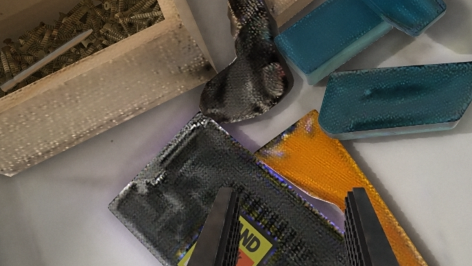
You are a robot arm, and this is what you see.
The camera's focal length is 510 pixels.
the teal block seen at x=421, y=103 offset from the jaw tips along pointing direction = 13.2 cm.
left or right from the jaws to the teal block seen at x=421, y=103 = Right.
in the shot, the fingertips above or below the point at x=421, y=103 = Below.
